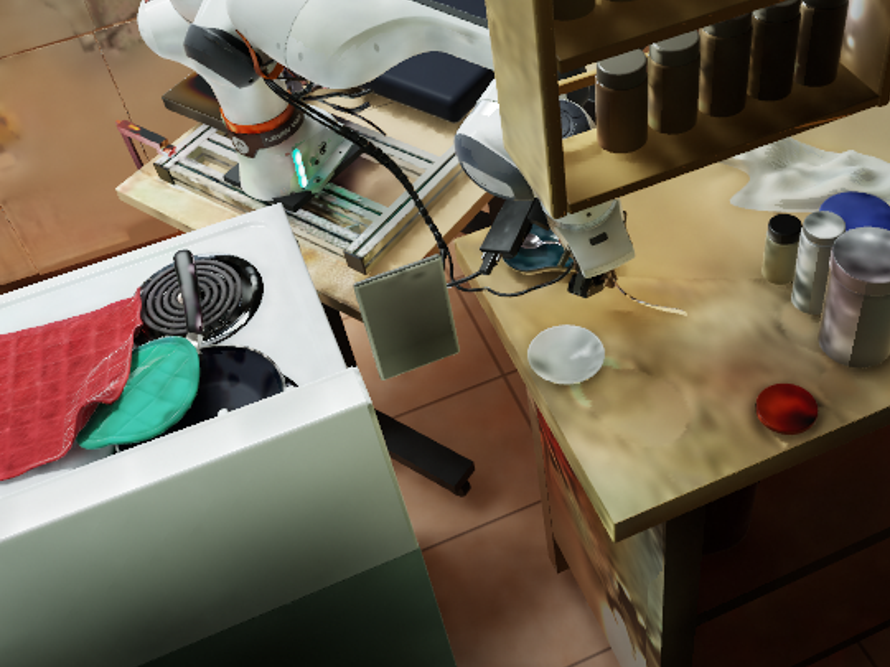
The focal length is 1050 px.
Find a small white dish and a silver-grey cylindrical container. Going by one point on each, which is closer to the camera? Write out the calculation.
Small white dish: pixel (582, 349), depth ≈ 135.4 cm
Silver-grey cylindrical container: pixel (871, 284), depth ≈ 119.5 cm
Depths: 119.5 < 135.4
Closer: silver-grey cylindrical container
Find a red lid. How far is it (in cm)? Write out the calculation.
Location: (795, 409)
Edges: (754, 409), (819, 409)
Size in pixels = 819 - 754 = 65 px
Actual size ≈ 7.6 cm
Depth = focal length · actual size / size in pixels = 1050 · 7.6 / 65 = 122.8 cm
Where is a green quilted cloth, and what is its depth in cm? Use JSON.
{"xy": [145, 414], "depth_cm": 127.3}
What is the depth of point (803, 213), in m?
1.506
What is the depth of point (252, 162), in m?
1.763
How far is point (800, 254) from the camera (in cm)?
131.8
